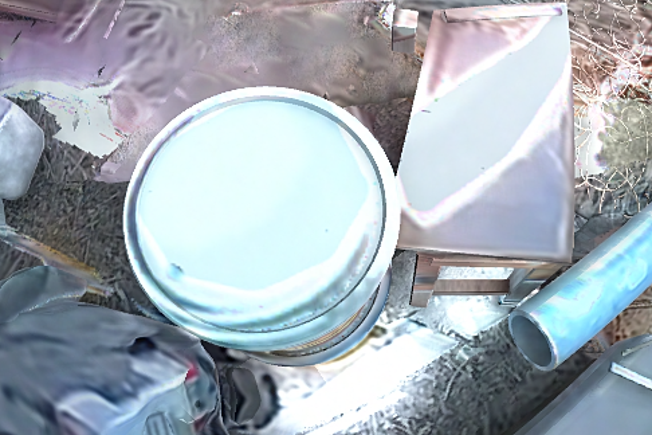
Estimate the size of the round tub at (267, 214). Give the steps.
Physical size: about 19.2 cm
Edges: (122, 219), (399, 219)
Size in pixels = 399 - 122 = 277 px
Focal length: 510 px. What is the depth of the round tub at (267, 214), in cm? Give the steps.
Distance from the camera = focal length * physical size / size in pixels = 510 * 19.2 / 277 = 35.4 cm
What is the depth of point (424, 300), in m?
0.586
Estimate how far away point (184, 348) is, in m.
0.560
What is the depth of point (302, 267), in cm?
33.6
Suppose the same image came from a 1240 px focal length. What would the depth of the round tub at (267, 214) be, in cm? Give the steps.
Distance from the camera = focal length * physical size / size in pixels = 1240 * 19.2 / 277 = 85.9 cm
